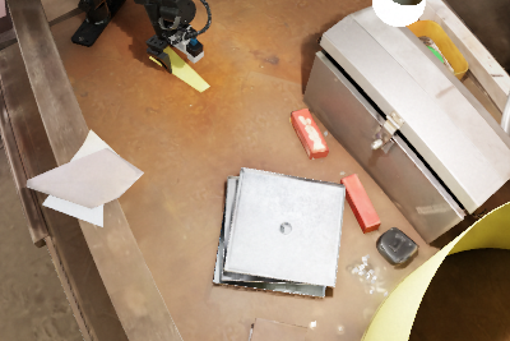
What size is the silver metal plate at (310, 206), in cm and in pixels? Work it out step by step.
Physical span ≈ 23.2 cm
Edge pixels: (232, 219), (340, 235)
Apparent span = √((340 - 232)² + (235 - 219)²) = 109 px
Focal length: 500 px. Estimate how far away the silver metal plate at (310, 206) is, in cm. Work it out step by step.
Depth = focal length · physical span / apparent span = 500 · 23.2 / 109 = 106.4 cm
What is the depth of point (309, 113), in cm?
113.2
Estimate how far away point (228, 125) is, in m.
1.157
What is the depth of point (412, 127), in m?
0.896
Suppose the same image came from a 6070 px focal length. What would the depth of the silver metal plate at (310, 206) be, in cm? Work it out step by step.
Depth = focal length · physical span / apparent span = 6070 · 23.2 / 109 = 1292.0 cm
